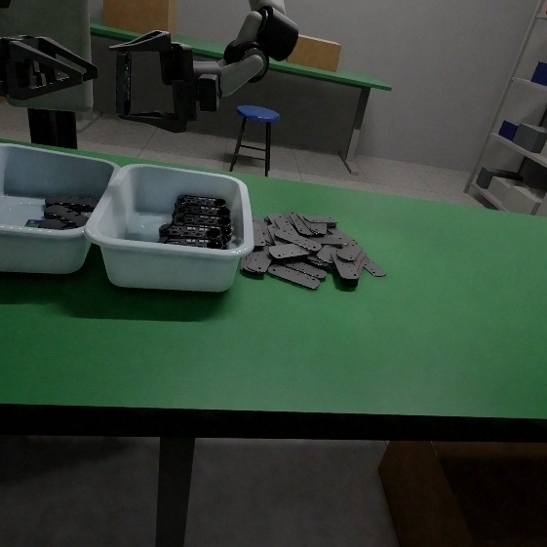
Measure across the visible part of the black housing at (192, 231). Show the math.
Actual span ≈ 8.5 cm
Edge pixels: (159, 230), (221, 232)
Apparent span = sqrt((221 - 159)^2 + (232 - 230)^2) = 62 px
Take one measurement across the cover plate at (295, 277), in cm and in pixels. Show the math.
Actual span ≈ 8.4 cm
Edge pixels: (269, 267), (318, 285)
Apparent span = sqrt((318 - 269)^2 + (285 - 267)^2) = 52 px
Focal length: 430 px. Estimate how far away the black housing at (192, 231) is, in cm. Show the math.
Depth = focal length * actual span / apparent span = 430 * 8.5 / 62 = 59.0 cm
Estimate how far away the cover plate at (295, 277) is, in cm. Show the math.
Depth = focal length * actual span / apparent span = 430 * 8.4 / 52 = 69.5 cm
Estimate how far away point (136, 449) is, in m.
1.177
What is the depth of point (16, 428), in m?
0.415
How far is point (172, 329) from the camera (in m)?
0.527
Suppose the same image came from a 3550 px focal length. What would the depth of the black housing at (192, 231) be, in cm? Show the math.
Depth = focal length * actual span / apparent span = 3550 * 8.5 / 62 = 486.7 cm
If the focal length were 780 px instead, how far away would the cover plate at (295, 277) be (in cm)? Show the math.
Depth = focal length * actual span / apparent span = 780 * 8.4 / 52 = 126.0 cm
